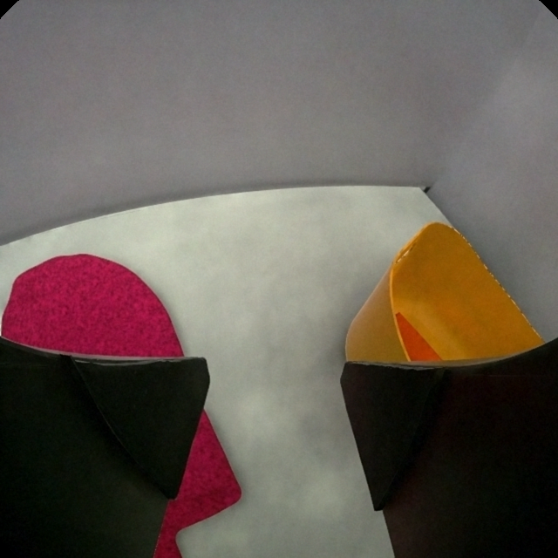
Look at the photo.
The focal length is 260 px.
the surface at (250, 557) vs the surface at (411, 431) farther	the surface at (250, 557)
the surface at (401, 229) depth (from camera)	17.5 inches
front-most of the surface at (364, 370), the surface at (275, 556)	the surface at (364, 370)
